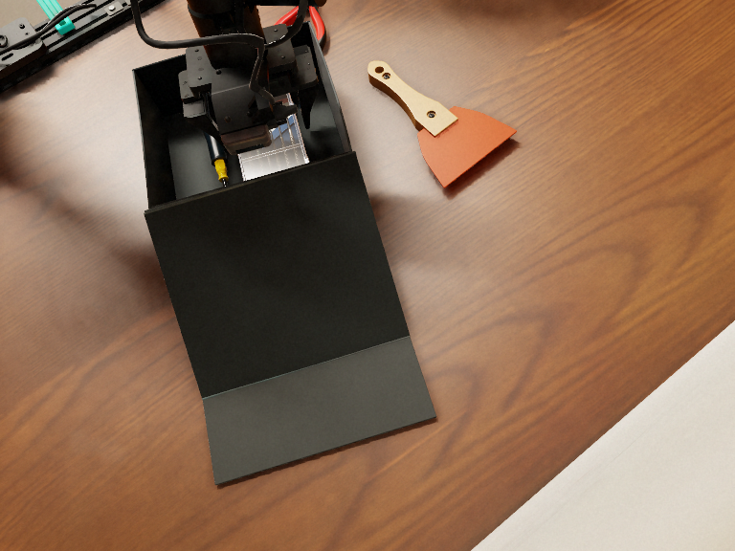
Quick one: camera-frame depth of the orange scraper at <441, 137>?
Measured from the camera, the orange scraper at <441, 137> is 59.1 cm away.

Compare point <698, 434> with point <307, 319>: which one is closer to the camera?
When point <698, 434> and point <307, 319> are compared by distance to the camera, the closer is point <698, 434>.

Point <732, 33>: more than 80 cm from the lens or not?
no

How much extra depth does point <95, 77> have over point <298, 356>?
Relative to point <298, 356>, point <95, 77> is further back by 18.3 cm.

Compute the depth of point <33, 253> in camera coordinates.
Measured from the camera, point <33, 253> is 59.7 cm away.

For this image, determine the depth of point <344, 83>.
The distance between the lens and point <344, 83> is 65.2 cm.

